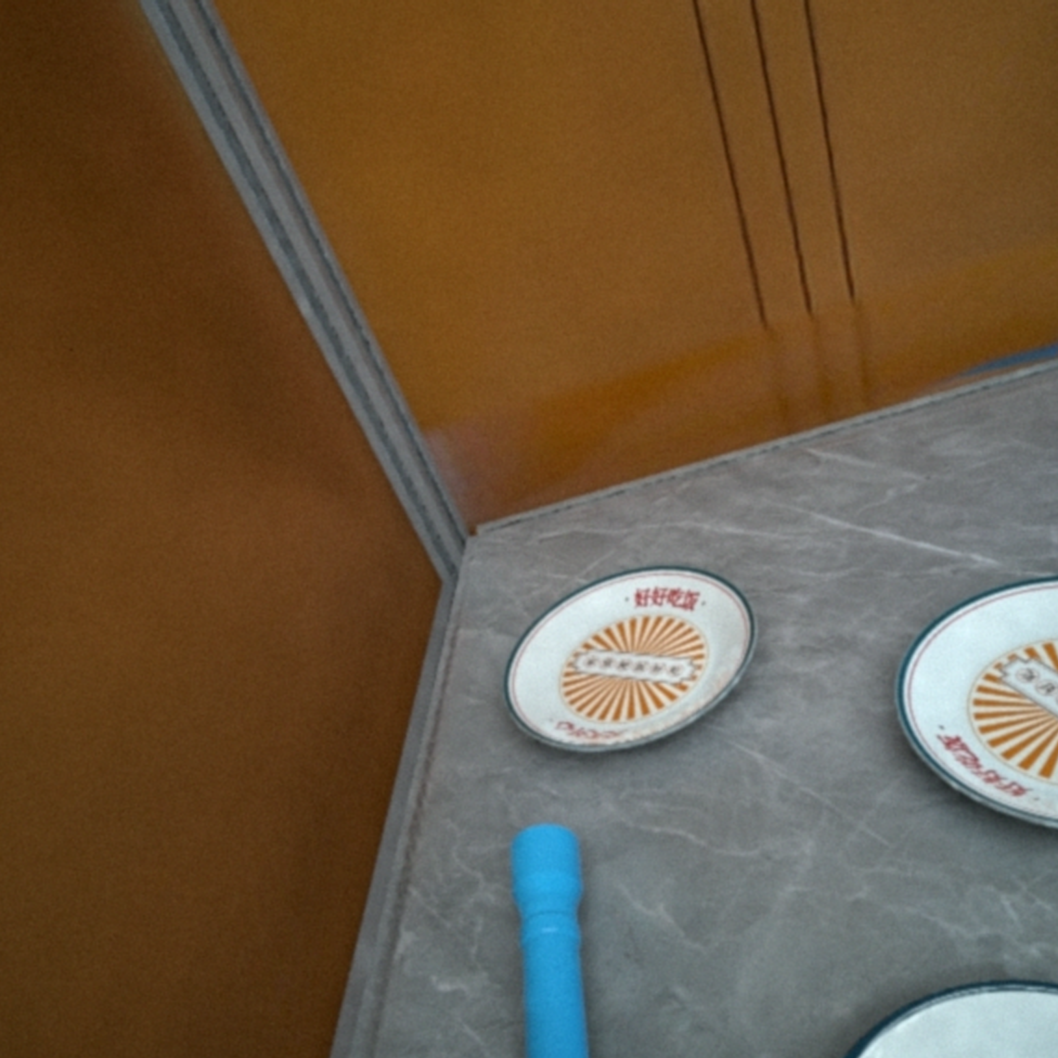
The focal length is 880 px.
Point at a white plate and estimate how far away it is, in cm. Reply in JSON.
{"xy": [656, 667], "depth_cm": 59.5}
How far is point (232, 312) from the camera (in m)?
0.60
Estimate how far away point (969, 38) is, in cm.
62.3
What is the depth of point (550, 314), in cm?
74.8
